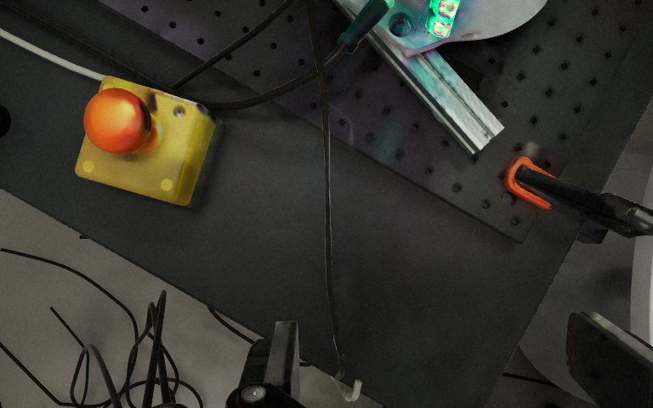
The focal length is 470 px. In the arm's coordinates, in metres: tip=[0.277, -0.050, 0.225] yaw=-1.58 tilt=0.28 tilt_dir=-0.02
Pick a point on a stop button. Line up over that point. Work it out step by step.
Stop button: at (147, 124)
Where the gripper would land: (366, 278)
Gap right in the image ≈ -0.139 m
Gap up in the image ≈ 0.105 m
Image right, in the arm's axes = (cos(yaw), sin(yaw)) = (cos(-1.58), sin(-1.58)) = (-0.009, -1.000)
Image up, in the arm's axes = (-sin(yaw), cos(yaw)) = (1.000, -0.009)
Move = gap right · image right + gap up · image up = -0.139 · (-0.009, -1.000) + 0.105 · (1.000, -0.009) = (0.106, 0.138) m
Target = tip + move = (0.277, -0.050) + (0.106, 0.138) = (0.383, 0.088) m
Distance to move = √(0.106² + 0.138²) = 0.174 m
Lined up before moving (within 0.02 m)? 0.174 ≥ 0.02, so no
